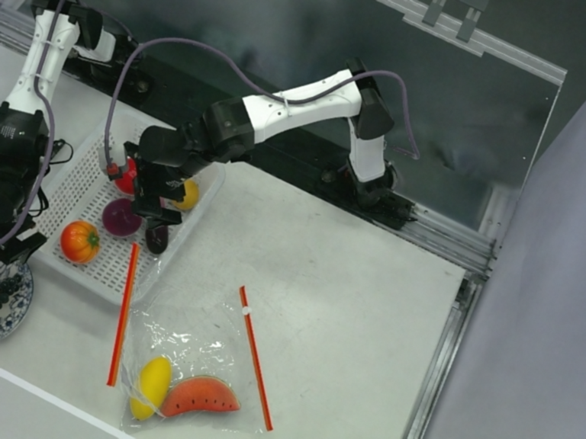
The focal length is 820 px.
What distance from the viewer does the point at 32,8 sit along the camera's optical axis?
4.311ft

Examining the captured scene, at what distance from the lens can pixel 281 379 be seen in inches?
60.98

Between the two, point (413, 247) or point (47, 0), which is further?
point (413, 247)

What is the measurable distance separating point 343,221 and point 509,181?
15.49 inches

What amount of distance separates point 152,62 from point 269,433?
0.84 metres

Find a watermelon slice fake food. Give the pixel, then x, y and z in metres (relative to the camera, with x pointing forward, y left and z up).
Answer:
[194, 399], at (1.470, 0.176, -0.322)

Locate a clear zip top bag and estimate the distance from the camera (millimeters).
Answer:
(135, 341), 1411 millimeters

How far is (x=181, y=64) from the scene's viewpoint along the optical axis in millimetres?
1813

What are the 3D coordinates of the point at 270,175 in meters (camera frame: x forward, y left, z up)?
(1.735, 0.047, 0.092)

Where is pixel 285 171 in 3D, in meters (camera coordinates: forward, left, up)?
(1.738, 0.015, 0.101)

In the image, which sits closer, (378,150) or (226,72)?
(378,150)

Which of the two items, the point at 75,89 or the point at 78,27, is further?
the point at 75,89

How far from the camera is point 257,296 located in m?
1.61

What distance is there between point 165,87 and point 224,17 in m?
0.24

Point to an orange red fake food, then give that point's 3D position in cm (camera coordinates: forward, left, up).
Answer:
[82, 237], at (152.6, 39.1, -3.3)

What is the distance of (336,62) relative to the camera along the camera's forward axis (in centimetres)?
188.1

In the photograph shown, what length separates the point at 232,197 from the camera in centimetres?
169.8

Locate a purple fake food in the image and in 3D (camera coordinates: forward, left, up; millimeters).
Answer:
(111, 221), at (1571, 346, -4)

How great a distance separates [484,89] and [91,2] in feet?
3.01

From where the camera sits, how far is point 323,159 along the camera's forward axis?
1.76m

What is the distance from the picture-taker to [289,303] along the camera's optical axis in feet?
5.30
